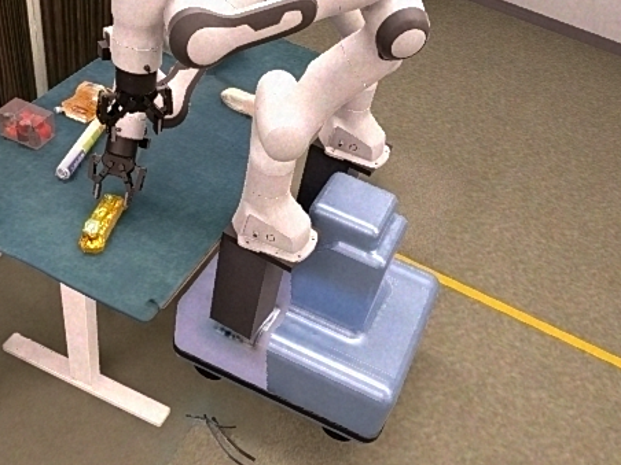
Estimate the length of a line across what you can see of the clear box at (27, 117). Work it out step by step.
Actual size: about 11.0 cm
Edges: (18, 142), (33, 104)
Size in pixels = sqrt((33 - 18)^2 + (142 - 104)^2) = 41 px
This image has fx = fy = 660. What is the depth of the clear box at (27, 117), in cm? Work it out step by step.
Depth = focal length * actual size / size in pixels = 660 * 11.0 / 41 = 177.1 cm
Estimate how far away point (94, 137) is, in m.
1.810
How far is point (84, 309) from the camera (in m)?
1.863
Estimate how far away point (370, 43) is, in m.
1.317
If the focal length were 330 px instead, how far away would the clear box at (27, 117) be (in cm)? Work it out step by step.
Depth = focal length * actual size / size in pixels = 330 * 11.0 / 41 = 88.5 cm
